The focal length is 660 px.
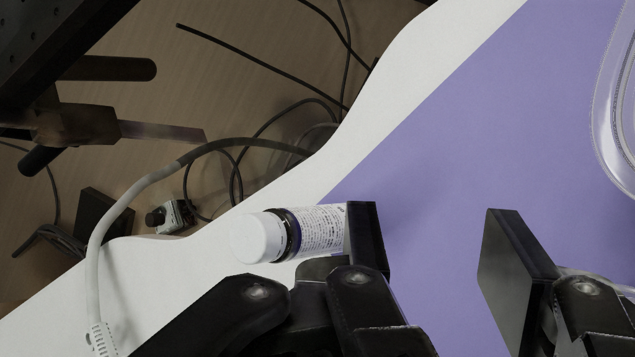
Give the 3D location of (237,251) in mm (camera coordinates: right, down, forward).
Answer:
(-33, 30, 275)

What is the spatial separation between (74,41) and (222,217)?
0.17 metres

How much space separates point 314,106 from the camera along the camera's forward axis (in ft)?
4.19

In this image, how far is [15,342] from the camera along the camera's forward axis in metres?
0.54

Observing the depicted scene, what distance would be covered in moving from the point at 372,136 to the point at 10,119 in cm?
30.0

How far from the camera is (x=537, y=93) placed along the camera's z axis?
0.904 feet

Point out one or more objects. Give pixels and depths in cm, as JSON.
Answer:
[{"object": "white bottle", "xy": [299, 231], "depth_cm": 28.1}]

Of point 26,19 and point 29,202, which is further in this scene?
point 29,202

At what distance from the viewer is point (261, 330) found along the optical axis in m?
0.11

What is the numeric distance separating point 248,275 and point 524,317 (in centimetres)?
5.8

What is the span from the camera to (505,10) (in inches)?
11.24

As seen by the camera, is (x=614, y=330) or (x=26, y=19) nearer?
(x=614, y=330)

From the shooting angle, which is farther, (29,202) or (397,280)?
(29,202)

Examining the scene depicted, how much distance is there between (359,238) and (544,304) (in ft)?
0.13

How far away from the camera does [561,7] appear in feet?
0.88

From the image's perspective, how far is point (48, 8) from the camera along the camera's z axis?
430mm

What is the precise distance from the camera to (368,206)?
16.2 centimetres

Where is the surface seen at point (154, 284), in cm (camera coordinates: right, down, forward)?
(-10.7, 6.9, 43.1)
